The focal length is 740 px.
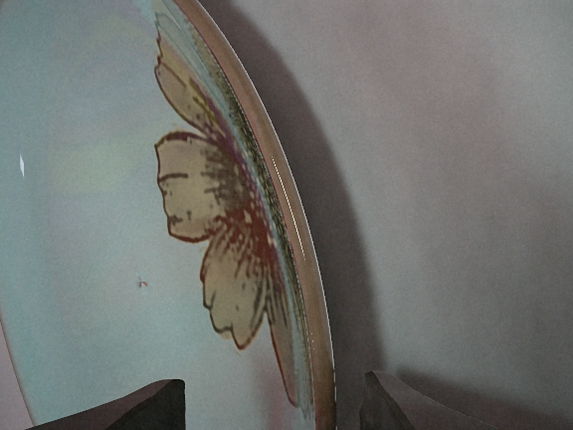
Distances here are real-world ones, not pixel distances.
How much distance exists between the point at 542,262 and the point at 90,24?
14.7cm

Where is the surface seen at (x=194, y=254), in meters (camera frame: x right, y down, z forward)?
(-0.025, 0.011, 0.200)

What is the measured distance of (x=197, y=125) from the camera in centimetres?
18.6

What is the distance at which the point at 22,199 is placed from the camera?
0.280 m

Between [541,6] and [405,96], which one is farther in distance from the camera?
[405,96]

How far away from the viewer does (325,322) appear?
0.140m

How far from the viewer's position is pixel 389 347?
16.1cm

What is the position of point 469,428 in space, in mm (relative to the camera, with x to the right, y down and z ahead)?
(25, 30, 102)

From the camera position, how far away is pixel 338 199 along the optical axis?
16.5 cm

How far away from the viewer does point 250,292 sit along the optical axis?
18.2 centimetres

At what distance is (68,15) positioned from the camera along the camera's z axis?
0.218m

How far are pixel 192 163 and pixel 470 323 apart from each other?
3.34 inches

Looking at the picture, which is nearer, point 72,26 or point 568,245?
point 568,245

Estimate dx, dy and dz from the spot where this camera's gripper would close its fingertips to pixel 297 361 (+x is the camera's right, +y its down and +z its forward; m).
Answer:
(0.006, -0.006, 0.017)

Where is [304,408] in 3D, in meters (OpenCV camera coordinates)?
(0.004, 0.043, 0.165)

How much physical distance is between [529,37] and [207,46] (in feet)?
0.206

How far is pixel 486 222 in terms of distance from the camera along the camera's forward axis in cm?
13.5

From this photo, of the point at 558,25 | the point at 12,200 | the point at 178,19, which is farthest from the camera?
the point at 12,200

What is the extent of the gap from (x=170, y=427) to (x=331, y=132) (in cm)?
7.1

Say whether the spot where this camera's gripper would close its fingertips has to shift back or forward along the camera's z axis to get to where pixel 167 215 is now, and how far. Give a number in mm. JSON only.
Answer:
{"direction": "forward", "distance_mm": 56}

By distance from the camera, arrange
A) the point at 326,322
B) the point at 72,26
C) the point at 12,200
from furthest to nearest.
1. the point at 12,200
2. the point at 72,26
3. the point at 326,322

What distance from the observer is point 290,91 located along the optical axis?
17.1 centimetres

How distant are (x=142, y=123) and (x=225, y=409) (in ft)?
0.272

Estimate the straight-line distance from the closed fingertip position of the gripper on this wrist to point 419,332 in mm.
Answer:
34

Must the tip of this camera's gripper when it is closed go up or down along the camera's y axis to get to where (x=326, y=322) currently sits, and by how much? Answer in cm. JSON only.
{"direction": "up", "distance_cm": 1.9}

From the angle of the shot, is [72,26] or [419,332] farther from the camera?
[72,26]

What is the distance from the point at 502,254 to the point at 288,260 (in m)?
0.047
